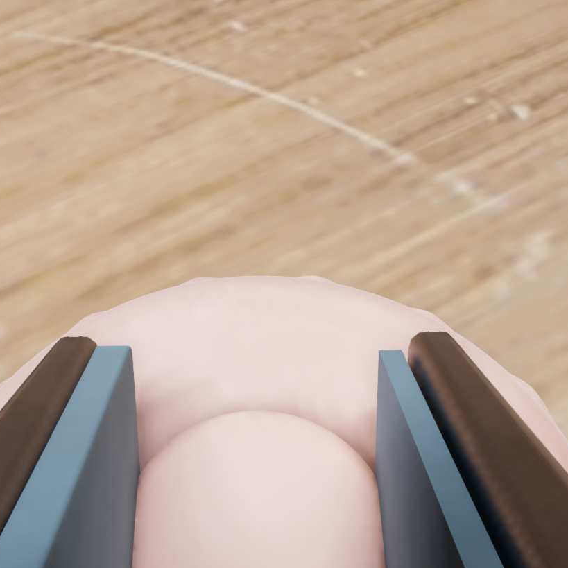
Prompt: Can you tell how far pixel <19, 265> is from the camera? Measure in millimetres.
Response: roughly 156 mm

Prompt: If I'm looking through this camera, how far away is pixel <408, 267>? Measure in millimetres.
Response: roughly 158 mm

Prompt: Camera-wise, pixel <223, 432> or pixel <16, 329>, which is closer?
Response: pixel <223, 432>

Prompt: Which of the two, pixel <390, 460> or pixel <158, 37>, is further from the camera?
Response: pixel <158, 37>

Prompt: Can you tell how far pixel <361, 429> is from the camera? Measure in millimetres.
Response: roughly 89 mm

